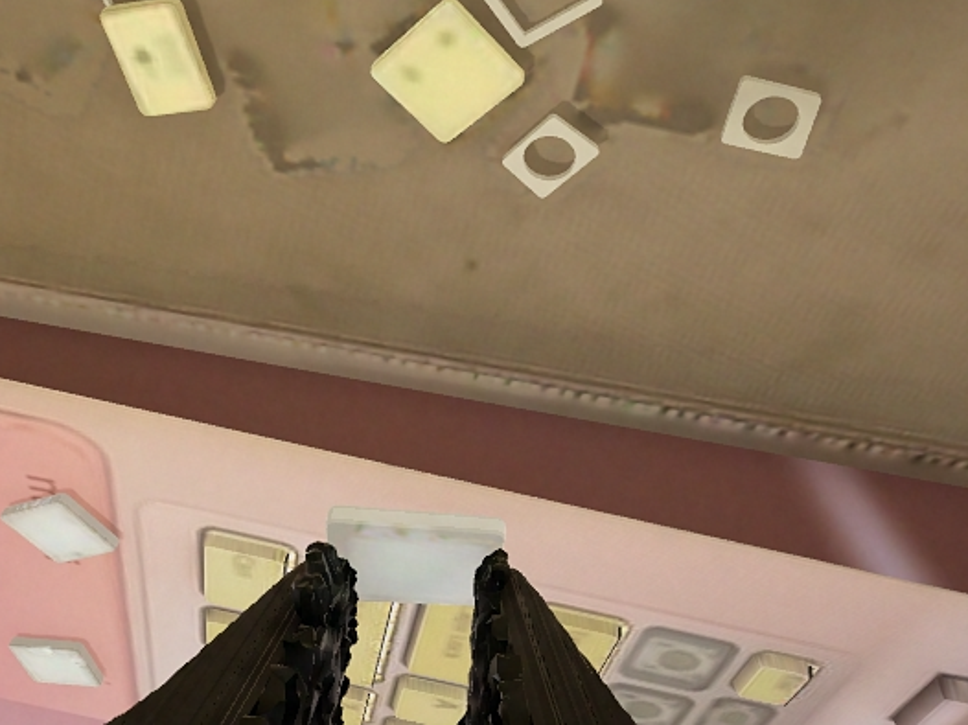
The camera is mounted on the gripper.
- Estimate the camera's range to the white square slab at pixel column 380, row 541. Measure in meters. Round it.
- 0.09 meters.
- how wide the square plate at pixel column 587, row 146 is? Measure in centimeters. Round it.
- 1 centimeter.
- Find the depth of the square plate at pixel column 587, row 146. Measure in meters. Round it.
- 0.11 meters.
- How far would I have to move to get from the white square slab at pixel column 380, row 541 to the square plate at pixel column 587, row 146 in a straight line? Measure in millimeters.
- 56 millimeters.
